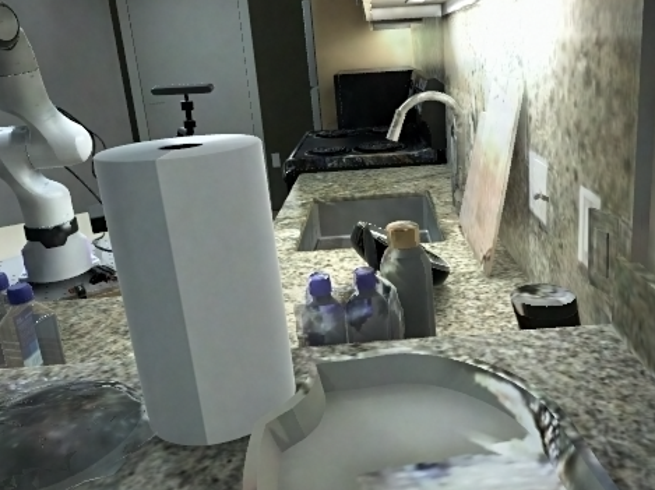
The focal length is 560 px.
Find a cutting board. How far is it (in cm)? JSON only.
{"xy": [504, 95], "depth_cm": 115.9}
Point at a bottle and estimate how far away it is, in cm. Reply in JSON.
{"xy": [397, 264], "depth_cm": 77.1}
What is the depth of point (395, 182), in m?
2.016
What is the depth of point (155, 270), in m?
0.496
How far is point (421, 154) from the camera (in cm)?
224.9
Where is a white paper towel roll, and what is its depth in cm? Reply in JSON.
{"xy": [211, 289], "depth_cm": 50.7}
